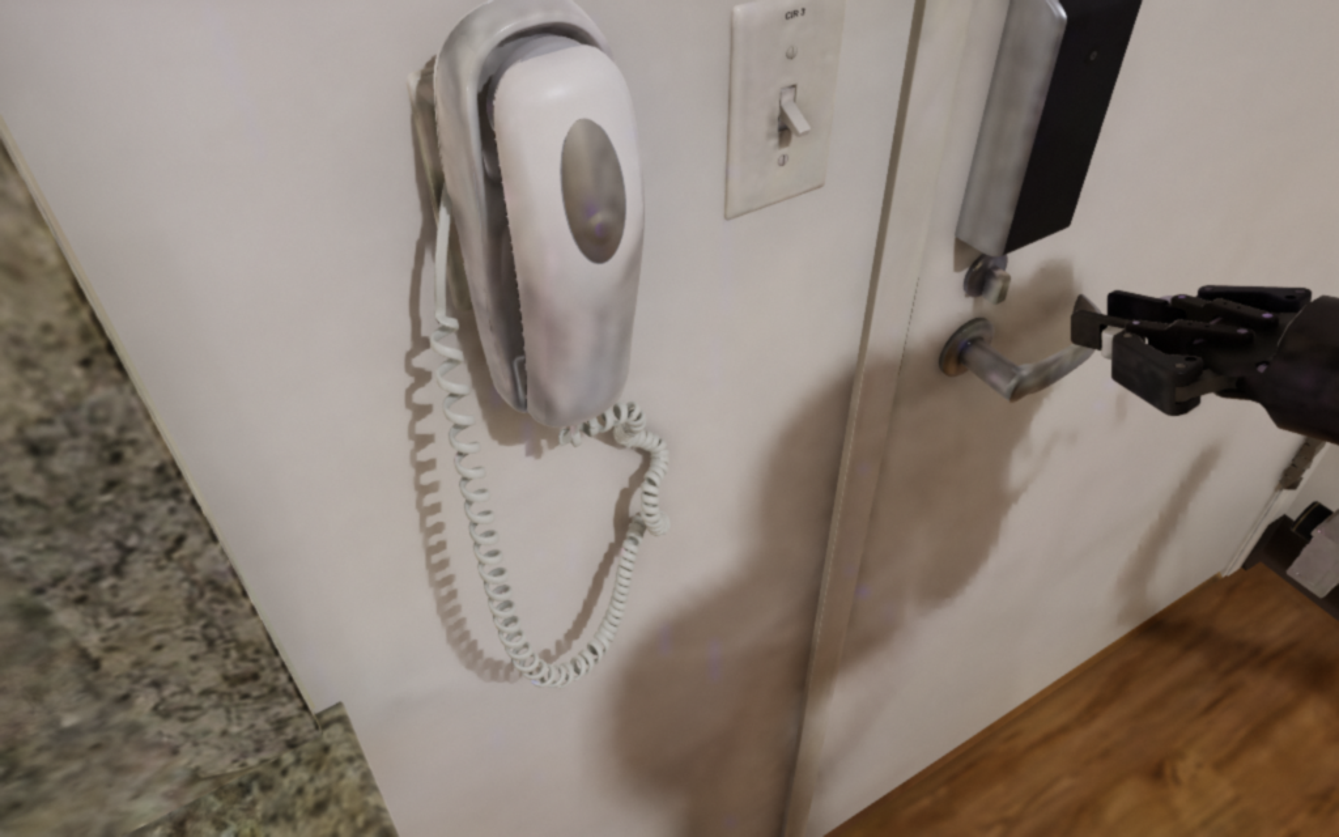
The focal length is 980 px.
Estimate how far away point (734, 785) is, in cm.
106.2
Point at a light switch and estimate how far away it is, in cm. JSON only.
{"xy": [779, 169], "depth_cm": 52.8}
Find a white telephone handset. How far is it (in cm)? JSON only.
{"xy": [544, 111], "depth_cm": 34.4}
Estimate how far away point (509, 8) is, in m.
0.353
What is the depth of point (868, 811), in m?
1.421
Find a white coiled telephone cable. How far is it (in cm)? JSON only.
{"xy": [654, 521], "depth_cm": 60.3}
